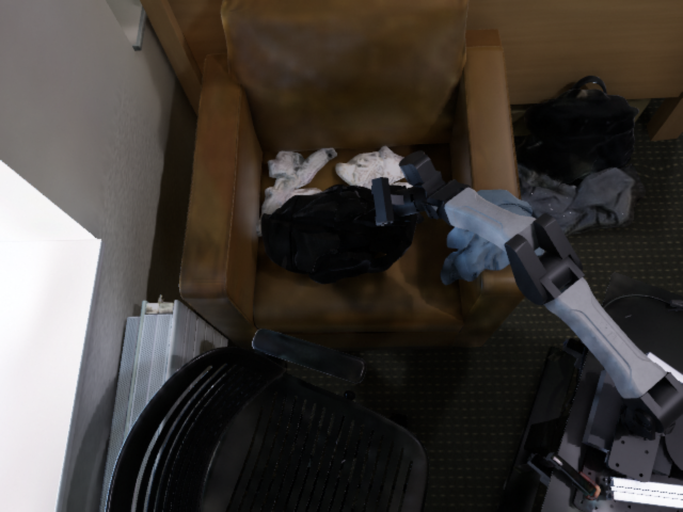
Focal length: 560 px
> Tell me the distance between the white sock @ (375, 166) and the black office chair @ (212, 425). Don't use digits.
Three feet.
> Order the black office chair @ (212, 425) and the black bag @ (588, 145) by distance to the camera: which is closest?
The black office chair.
